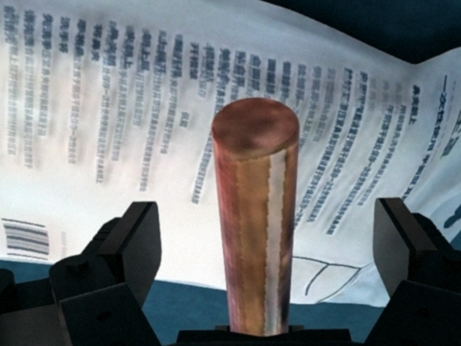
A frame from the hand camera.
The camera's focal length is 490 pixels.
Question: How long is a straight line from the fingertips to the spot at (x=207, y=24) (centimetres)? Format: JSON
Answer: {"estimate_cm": 10.4}

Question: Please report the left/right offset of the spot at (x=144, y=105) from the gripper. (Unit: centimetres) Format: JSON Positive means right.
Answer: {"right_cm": -5.5}

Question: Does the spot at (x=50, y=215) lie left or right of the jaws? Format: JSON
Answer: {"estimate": "left"}

